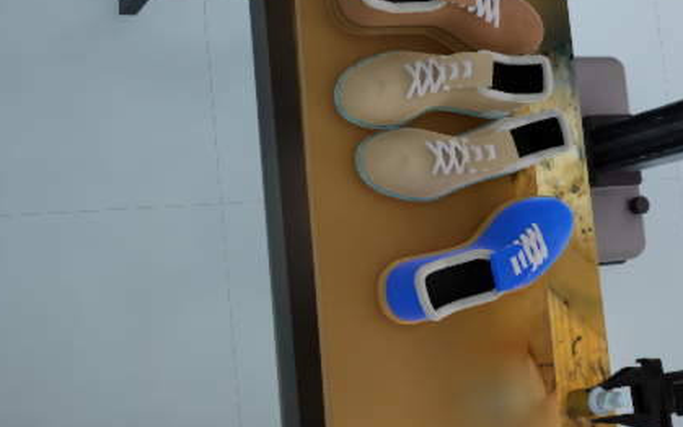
1. How far back from the lens is the blue shoe at <481, 277>?
[a] 1.41 m
[b] 0.76 m
[c] 4.85 m
[d] 2.61 m
a
2. I want to know how far the beige shoe at <413, 93> is from the camera.
[a] 1.35 m
[b] 1.89 m
[c] 0.96 m
a
3. How much more remote from the camera is the point at <582, 82> than the brown shoe at <416, 10>?
[a] 0.67 m
[b] 1.33 m
b
4. At what distance from the camera does the point at <636, 209> appear?
[a] 4.00 m
[b] 2.64 m
b
